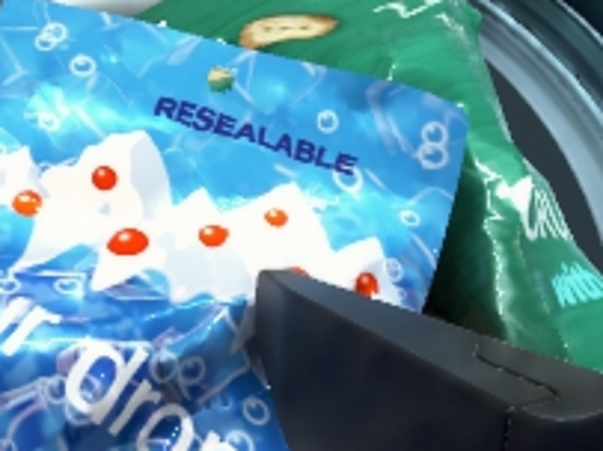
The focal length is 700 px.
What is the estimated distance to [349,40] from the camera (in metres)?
0.159

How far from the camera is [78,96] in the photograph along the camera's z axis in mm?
116

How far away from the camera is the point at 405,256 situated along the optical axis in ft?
0.384

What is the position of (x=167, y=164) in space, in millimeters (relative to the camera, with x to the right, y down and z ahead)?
(-23, -10, 116)

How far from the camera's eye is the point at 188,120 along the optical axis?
0.389ft

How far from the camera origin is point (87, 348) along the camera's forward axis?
90mm

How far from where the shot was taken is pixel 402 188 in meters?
0.123

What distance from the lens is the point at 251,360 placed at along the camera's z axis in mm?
106

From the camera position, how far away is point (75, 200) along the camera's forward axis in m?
0.112

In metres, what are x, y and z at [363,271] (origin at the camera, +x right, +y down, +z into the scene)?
(0.007, 0.006, 0.113)

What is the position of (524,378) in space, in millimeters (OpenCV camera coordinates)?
(16, 11, 63)

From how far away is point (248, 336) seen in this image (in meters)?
0.104
